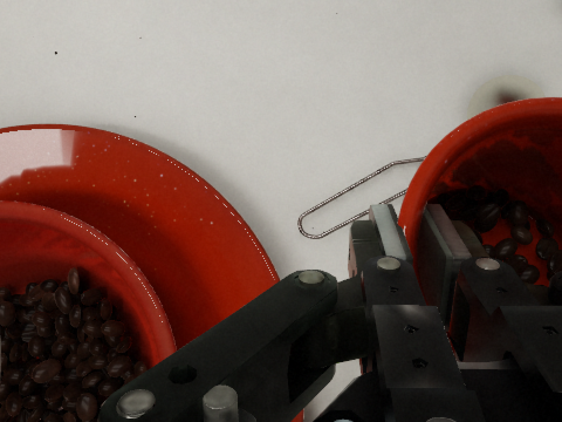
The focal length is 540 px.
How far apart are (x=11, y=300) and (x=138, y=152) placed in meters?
0.098

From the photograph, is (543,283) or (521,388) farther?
(543,283)

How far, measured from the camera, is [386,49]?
11.41 inches

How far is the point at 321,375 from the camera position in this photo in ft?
0.402

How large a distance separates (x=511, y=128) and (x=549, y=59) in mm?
155

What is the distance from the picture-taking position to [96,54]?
0.300m

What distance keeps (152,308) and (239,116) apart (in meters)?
0.118

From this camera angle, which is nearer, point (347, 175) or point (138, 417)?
point (138, 417)

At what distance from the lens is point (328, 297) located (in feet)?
0.380

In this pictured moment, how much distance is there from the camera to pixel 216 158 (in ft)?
0.937

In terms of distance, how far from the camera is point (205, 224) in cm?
25.9

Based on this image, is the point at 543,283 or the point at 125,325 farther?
the point at 125,325

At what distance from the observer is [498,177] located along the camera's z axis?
21.1cm

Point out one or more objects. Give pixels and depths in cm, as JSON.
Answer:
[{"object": "coffee beans", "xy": [14, 405], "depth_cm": 25.1}]

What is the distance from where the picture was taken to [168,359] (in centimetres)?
9.6

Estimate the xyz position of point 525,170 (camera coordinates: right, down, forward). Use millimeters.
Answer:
(89, -15, 198)

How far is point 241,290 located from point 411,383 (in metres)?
0.176

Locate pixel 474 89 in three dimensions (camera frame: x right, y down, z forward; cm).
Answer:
(10.1, -6.3, 28.3)
